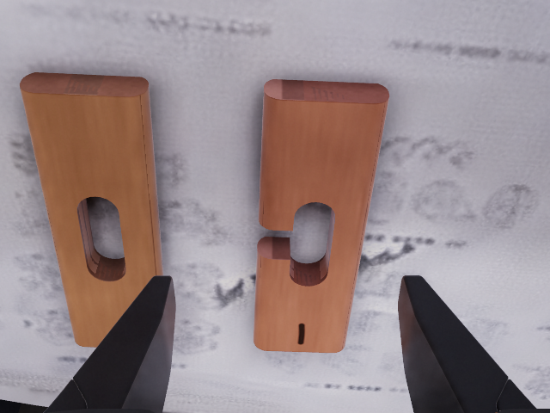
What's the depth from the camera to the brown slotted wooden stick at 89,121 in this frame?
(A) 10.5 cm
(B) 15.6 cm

(B) 15.6 cm

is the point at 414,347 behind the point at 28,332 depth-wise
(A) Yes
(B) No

(B) No

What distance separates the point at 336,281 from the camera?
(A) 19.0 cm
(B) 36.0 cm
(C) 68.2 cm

(A) 19.0 cm

